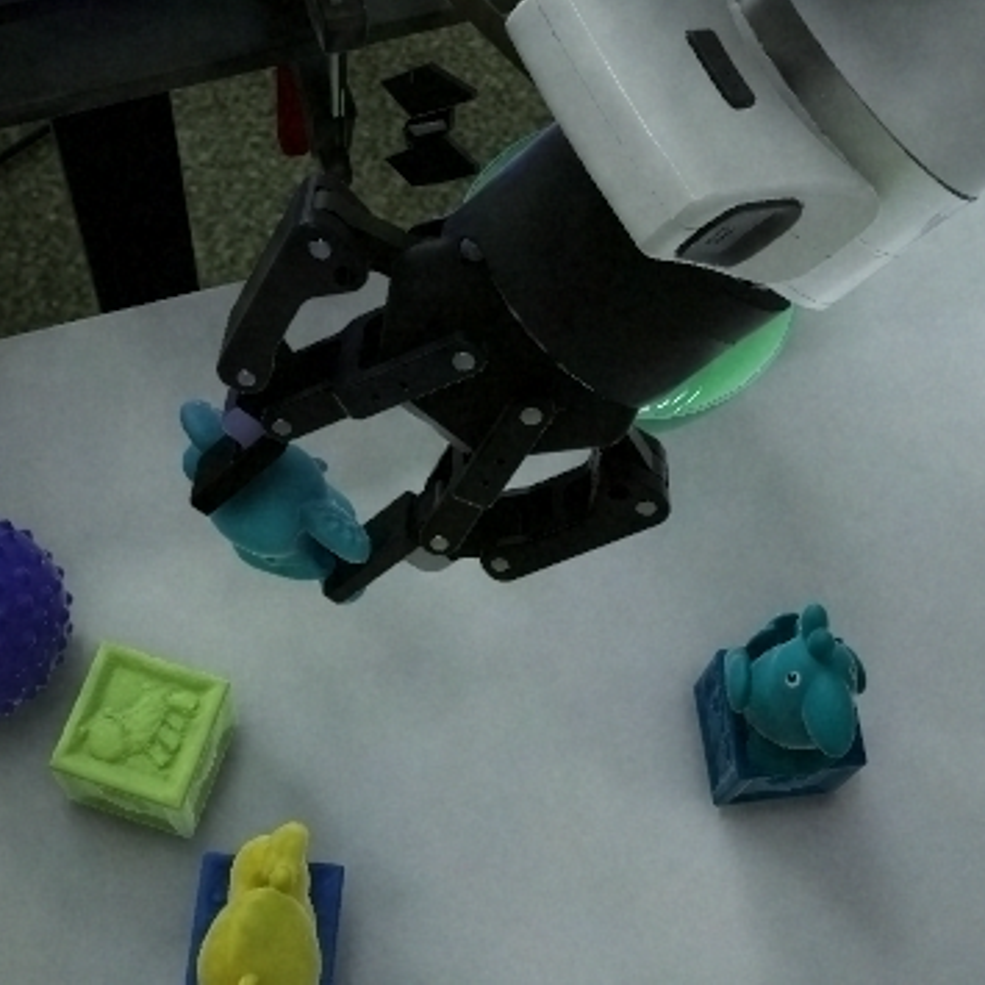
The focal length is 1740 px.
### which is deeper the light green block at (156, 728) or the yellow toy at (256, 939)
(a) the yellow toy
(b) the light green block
(b)

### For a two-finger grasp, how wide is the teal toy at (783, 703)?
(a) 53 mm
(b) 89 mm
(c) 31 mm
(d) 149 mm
(a)

